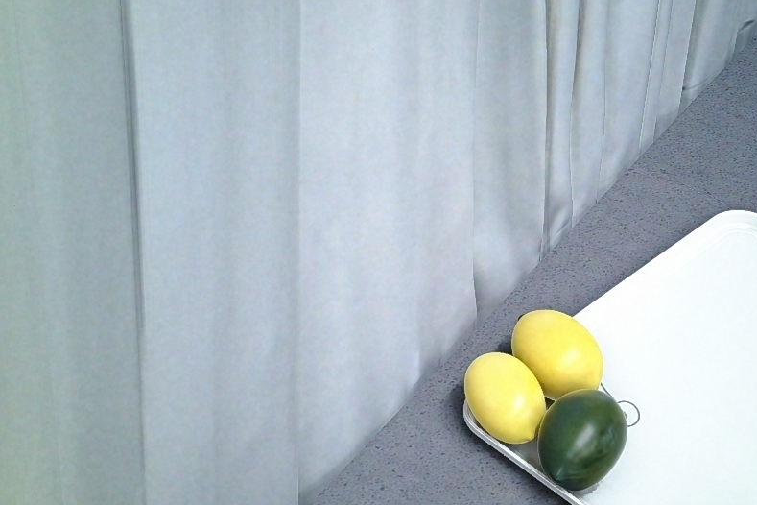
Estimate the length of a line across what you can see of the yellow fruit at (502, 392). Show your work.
True size ≈ 7.8 cm
Opposite edges: (483, 354), (527, 441)
Size in the image = √((527 - 483)² + (441 - 354)²) = 97 px
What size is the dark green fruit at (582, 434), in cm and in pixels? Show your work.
True size ≈ 8.0 cm
Opposite edges: (549, 479), (611, 397)
Size in the image = √((611 - 549)² + (479 - 397)²) = 103 px
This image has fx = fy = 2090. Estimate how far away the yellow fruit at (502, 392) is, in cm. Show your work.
Depth = focal length × true size / size in the image = 2090 × 7.8 / 97 = 168.1 cm
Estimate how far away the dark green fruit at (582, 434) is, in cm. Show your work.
Depth = focal length × true size / size in the image = 2090 × 8.0 / 103 = 162.3 cm
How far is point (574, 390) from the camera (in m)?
1.617
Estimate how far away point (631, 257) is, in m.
1.795
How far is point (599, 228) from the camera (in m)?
1.821
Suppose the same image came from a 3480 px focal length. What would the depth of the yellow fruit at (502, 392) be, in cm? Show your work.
Depth = focal length × true size / size in the image = 3480 × 7.8 / 97 = 279.8 cm
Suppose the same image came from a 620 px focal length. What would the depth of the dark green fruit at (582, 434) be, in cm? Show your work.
Depth = focal length × true size / size in the image = 620 × 8.0 / 103 = 48.2 cm
